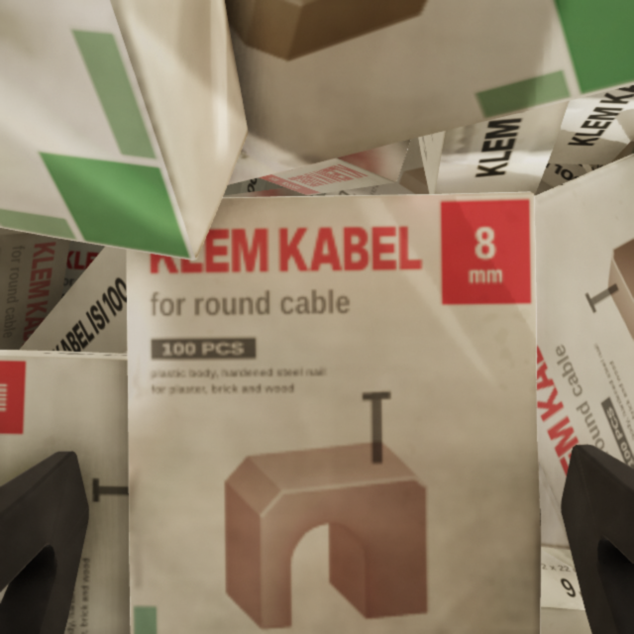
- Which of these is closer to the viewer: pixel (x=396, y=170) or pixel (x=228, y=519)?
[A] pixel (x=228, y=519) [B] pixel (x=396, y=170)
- A
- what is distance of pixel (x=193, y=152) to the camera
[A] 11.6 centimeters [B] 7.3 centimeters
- B
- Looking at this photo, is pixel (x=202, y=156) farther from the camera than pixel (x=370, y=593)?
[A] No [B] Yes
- A
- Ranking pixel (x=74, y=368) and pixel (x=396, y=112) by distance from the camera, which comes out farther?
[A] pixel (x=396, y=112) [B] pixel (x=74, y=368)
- B
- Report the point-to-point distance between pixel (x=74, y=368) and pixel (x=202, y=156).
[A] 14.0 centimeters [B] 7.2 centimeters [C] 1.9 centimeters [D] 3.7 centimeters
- B
